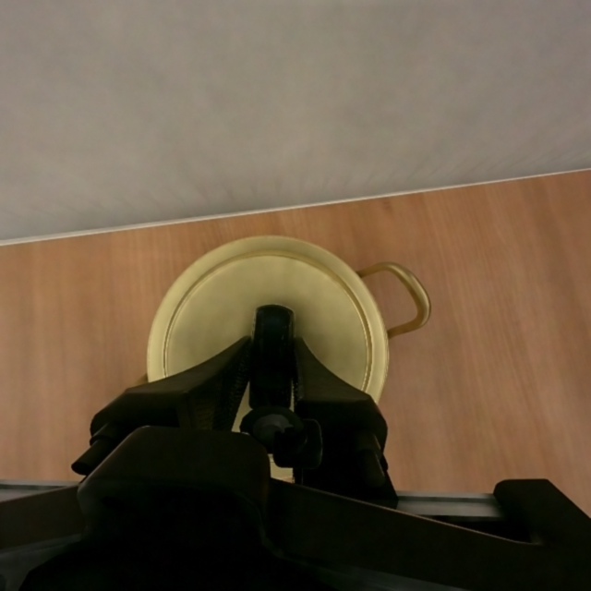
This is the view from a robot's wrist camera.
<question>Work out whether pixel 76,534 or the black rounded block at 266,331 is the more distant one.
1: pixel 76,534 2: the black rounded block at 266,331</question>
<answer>2</answer>
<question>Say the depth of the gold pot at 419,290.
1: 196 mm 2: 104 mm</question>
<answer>2</answer>
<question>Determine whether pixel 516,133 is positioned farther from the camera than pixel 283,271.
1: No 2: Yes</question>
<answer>2</answer>
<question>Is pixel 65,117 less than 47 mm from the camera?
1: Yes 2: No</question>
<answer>2</answer>
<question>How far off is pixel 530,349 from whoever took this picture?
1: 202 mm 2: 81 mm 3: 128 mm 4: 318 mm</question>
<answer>1</answer>
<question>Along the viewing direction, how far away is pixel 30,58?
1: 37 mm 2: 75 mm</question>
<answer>2</answer>
